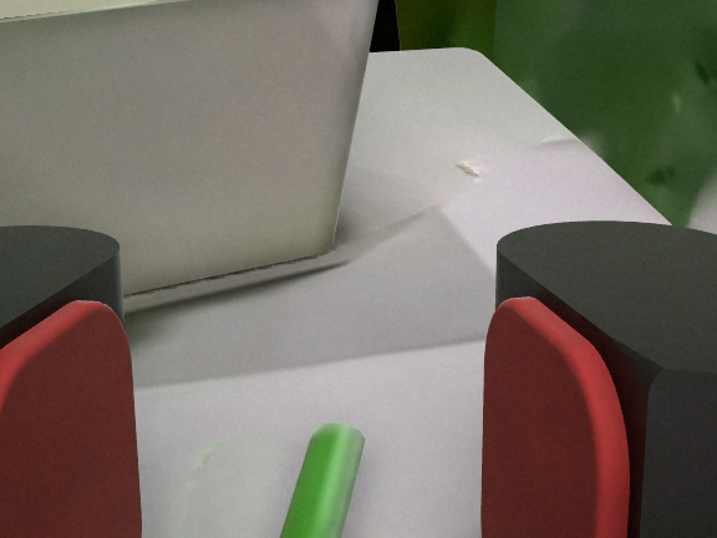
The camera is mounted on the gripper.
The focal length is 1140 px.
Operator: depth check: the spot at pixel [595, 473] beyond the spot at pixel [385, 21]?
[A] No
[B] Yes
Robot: A
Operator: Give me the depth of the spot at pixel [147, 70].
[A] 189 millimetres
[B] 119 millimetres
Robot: A
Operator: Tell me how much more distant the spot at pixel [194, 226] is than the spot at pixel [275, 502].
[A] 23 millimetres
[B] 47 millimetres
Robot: B
